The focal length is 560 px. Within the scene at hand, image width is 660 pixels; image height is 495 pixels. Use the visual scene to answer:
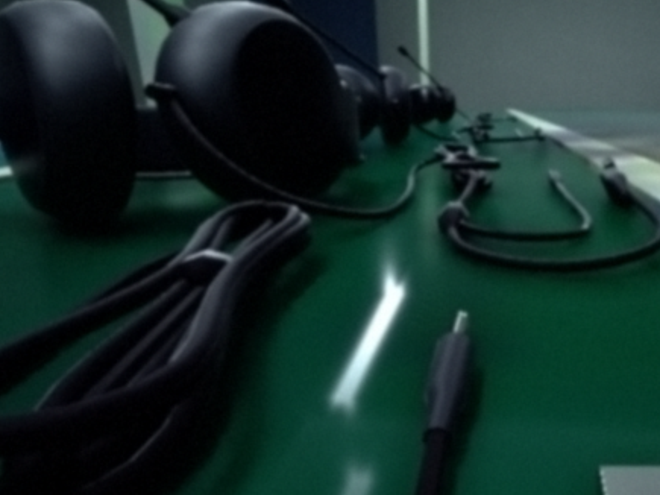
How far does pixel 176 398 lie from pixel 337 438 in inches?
0.90

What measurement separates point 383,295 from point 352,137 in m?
0.174

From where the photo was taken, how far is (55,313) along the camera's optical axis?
0.470 feet

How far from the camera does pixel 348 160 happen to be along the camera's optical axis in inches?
11.59

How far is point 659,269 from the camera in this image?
0.447 ft

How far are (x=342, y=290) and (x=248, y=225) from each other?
4.8 cm

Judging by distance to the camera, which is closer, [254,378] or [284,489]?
[284,489]

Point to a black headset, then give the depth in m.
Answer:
[47, 94], 0.204 m

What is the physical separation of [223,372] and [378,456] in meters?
0.039

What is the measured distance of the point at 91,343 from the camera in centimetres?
12.2

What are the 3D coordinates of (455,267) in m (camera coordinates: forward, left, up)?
(0.153, -0.036, -0.006)

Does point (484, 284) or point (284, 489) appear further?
point (484, 284)

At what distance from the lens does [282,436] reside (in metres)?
0.079

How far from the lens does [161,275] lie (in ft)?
0.373

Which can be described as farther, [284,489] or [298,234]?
[298,234]

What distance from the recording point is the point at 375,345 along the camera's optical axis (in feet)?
0.350

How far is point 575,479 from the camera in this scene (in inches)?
2.39

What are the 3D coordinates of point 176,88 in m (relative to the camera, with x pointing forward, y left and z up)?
(0.206, 0.046, 0.050)
